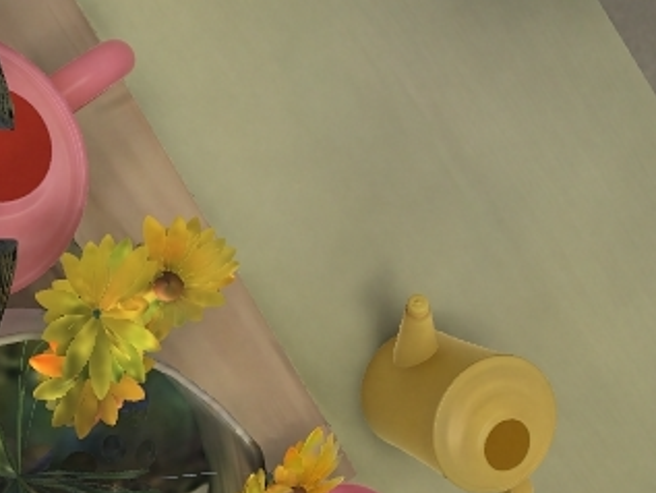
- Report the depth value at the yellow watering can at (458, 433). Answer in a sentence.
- From where the picture was taken, the yellow watering can at (458, 433) is about 0.517 m away.
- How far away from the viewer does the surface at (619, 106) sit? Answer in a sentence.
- In this image, the depth of the surface at (619, 106) is roughly 0.689 m.
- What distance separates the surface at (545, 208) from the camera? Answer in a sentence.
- The camera is separated from the surface at (545, 208) by 0.669 m.
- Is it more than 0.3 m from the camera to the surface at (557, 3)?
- Yes
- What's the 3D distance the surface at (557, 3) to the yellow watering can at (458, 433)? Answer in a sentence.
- In the real scene, the surface at (557, 3) and the yellow watering can at (458, 433) are separated by 0.364 m, point to point.
